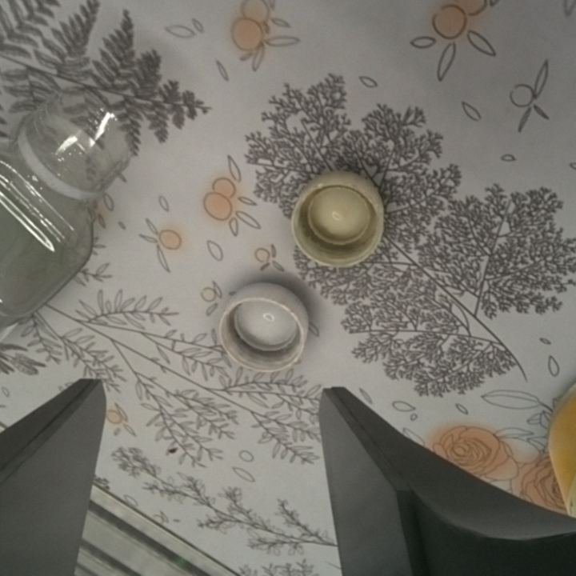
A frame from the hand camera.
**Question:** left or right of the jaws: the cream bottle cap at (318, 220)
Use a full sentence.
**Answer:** To grasp the cream bottle cap at (318, 220), the jaws have to slide right.

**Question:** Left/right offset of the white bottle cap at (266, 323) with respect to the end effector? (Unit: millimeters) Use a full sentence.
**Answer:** The horizontal offset in the image from the tool tip to the white bottle cap at (266, 323) is 14 mm to the right.

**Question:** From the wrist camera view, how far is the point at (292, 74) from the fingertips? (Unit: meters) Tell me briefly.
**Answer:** The point at (292, 74) lies roughly 0.106 m from the fingertips.

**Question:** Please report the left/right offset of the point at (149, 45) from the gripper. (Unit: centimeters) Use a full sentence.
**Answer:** The lateral move that lines the hand up with the point at (149, 45) is 2.4 cm to the left.

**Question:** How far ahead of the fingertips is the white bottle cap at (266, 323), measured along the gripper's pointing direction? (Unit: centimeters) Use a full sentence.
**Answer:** Moving straight along its axis, the tool tip reaches the level of the white bottle cap at (266, 323) after 7.1 cm.

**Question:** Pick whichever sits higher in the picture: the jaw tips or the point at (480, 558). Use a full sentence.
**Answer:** The jaw tips are higher in the picture.

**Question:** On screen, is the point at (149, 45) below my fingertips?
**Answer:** No.

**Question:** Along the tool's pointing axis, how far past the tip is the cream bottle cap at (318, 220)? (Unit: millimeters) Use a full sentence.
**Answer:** In the gripper's forward direction, the gap from the tips to the cream bottle cap at (318, 220) measures 81 mm.

